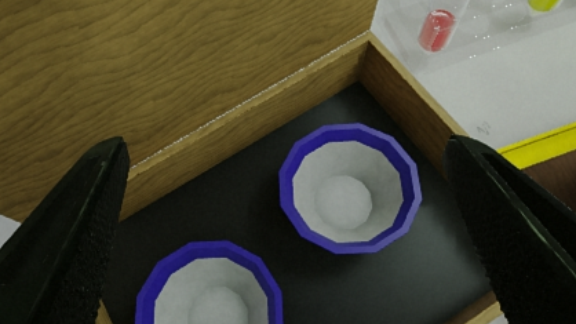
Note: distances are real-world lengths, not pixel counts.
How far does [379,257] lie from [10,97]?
0.224 m

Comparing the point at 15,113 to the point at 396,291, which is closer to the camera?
the point at 15,113

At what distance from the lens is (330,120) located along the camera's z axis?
0.322 metres

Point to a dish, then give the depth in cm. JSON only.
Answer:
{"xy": [356, 210], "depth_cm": 28.6}

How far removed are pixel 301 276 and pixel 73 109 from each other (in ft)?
0.552

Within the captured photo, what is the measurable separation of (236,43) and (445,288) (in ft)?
0.635

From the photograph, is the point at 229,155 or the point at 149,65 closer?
the point at 149,65

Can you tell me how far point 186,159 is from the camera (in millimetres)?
277

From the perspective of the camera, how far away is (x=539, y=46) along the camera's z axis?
0.446m

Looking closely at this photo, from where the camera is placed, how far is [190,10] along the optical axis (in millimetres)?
185

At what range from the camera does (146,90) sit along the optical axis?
0.209 meters

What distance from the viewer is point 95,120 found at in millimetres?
204

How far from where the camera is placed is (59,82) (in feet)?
0.563

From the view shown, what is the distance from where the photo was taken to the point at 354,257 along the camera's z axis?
0.924 ft

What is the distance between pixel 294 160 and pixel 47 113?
0.460ft

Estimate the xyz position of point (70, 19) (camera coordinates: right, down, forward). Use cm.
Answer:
(-7.9, -5.1, 15.2)

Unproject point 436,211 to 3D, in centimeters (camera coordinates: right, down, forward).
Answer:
(9.6, 3.4, 29.4)
